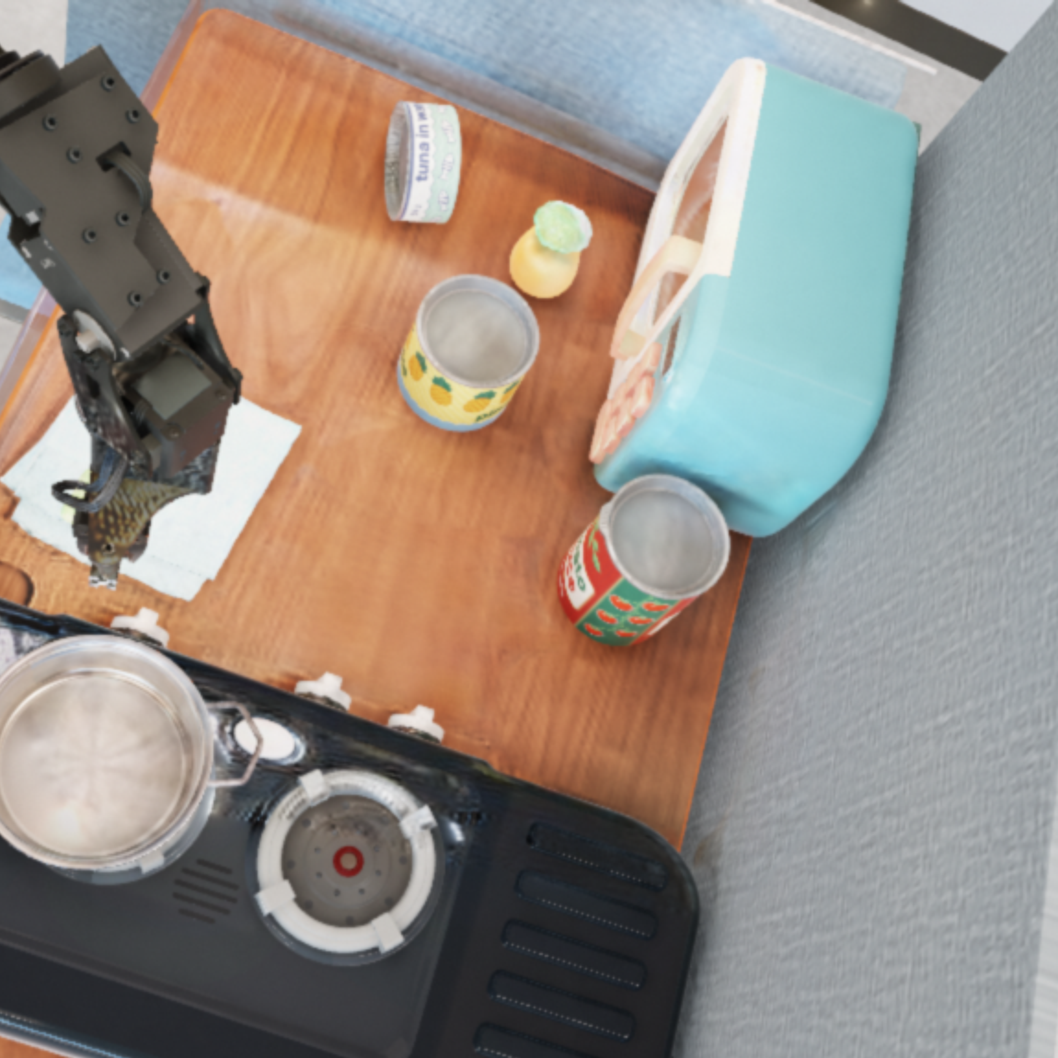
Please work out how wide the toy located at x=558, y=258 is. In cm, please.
Best guess: 3.5 cm.
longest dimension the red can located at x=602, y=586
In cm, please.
Somewhere around 10.1 cm.
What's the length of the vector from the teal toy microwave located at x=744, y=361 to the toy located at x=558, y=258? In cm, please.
My estimate is 17.4 cm.
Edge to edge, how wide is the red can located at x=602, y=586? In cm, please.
roughly 6.2 cm
